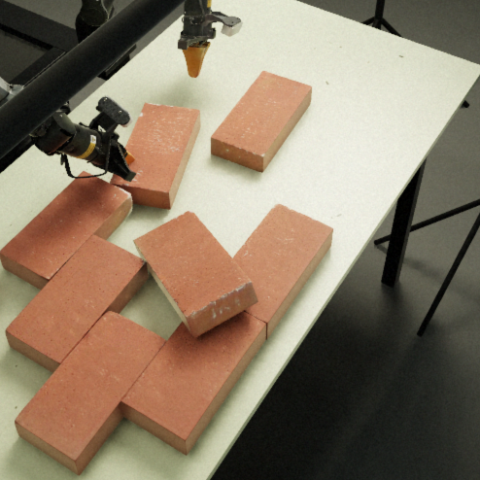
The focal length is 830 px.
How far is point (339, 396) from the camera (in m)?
2.125
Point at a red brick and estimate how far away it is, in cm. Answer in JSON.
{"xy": [70, 314], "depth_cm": 137.4}
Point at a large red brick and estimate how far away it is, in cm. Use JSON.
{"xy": [53, 226], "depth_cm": 151.0}
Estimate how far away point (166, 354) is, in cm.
131.6
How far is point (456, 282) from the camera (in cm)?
237.1
